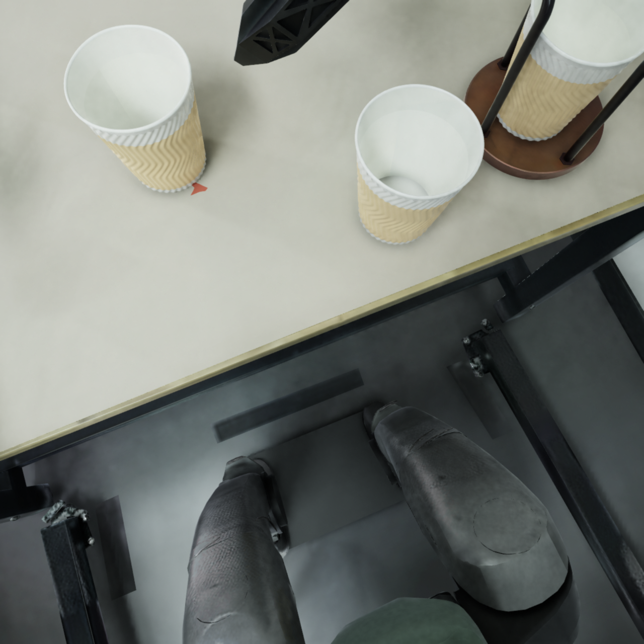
[request] What is the distance between the camera and point [474, 236]? In centimeters, please. Leave out the unit.
[reply] 35
[request] What is the distance between the camera and point [428, 561]? In centimeters, please. Leave out the unit.
[reply] 101
[request] What is the distance between the camera and point [415, 260]? In centimeters, please. Leave out the unit.
[reply] 34
[request] What is the distance between the camera and point [71, 317]? In centimeters, please. Leave out the unit.
[reply] 33
[request] What is the distance between the camera and point [525, 600]? In centimeters, please. Leave out the unit.
[reply] 36
[request] What is the distance between the camera and point [532, 547]? In centimeters, please. Leave out the unit.
[reply] 37
